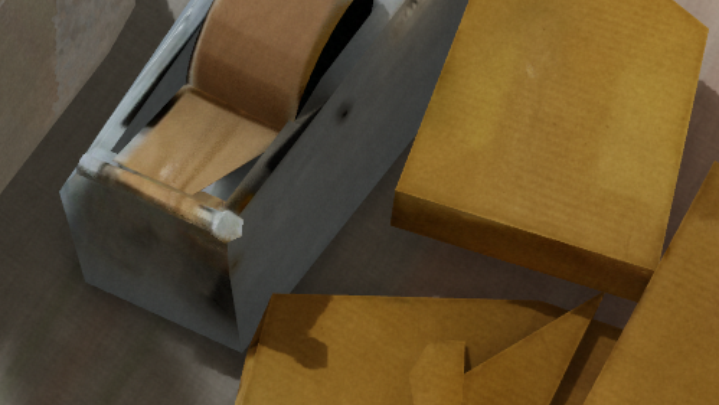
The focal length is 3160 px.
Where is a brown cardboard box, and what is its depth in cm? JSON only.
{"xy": [571, 98], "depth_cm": 143.6}
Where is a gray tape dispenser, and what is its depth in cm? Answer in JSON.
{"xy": [277, 87], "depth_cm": 141.3}
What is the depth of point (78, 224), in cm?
142.8
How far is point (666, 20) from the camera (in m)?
1.46
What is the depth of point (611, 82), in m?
1.44
